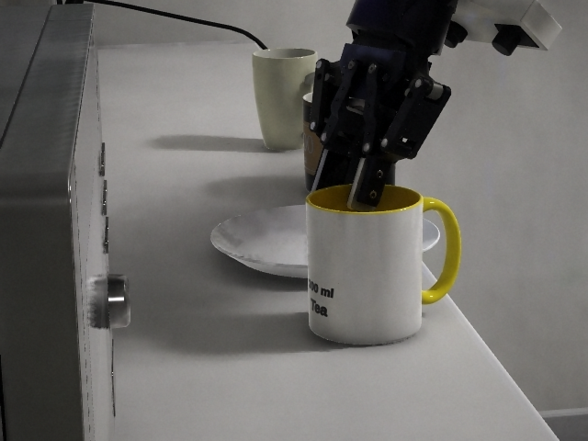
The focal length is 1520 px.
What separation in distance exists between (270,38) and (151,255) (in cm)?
116.7

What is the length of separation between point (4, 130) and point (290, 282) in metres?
0.684

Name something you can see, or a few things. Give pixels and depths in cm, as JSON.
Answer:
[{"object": "white mug", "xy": [373, 310], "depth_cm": 103.9}]

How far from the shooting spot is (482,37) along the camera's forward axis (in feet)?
3.773

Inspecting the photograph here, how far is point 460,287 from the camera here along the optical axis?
8.335 ft

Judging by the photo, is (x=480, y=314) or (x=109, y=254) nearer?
(x=109, y=254)

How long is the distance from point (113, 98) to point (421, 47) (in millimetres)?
942

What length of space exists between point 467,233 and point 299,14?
1.519 feet

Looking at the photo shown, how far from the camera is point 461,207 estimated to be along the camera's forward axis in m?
2.504

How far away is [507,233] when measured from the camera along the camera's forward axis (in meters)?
2.527

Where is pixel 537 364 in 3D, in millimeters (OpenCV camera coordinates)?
(417, 246, 2597)

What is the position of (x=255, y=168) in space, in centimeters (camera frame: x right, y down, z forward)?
(-3.9, -5.3, 156.3)

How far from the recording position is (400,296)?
1044mm

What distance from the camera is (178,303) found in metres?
1.144

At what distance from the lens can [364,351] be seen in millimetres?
1037

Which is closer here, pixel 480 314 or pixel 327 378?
pixel 327 378

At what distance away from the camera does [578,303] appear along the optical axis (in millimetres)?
2578

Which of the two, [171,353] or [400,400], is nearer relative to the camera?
[400,400]
